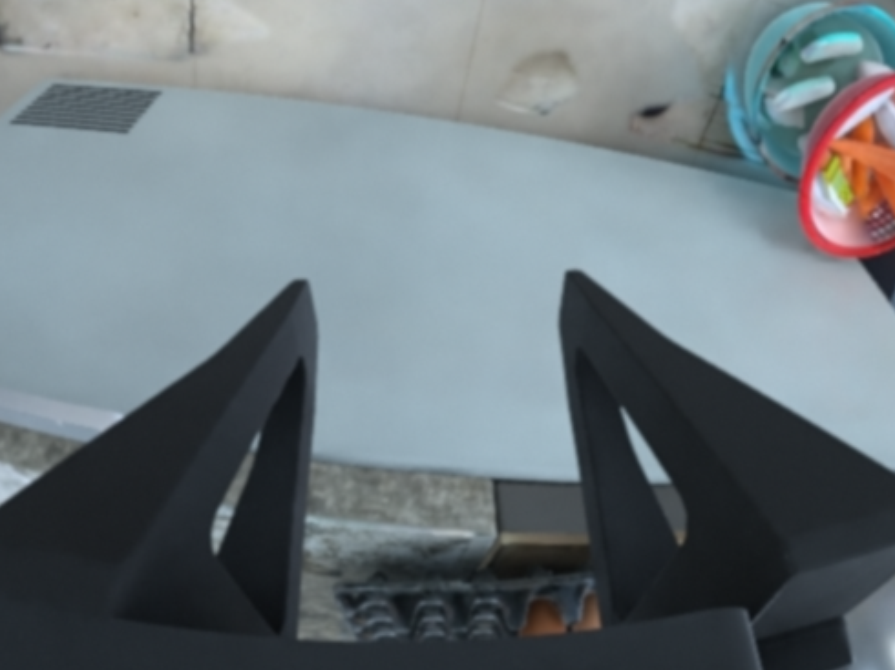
How far ahead of the fingertips is the point at 442,459, measured along the gripper's pointing direction in inches? No need to be exact. Just the number.
Answer:
8
what's the side-to-side gap from the fingers to the point at 585,586
Report lengths in inches. No need to be exact. Just the number. Count right as positive.
Answer:
5
whats the distance to the point at 446,603 from the gripper fingers
Report lengths in inches. No need to be exact. Just the number.
Answer:
16
How far must I push the gripper forward so the fingertips line up with the point at 585,586 in inches? No need to be exact. Just the number.
Answer:
3
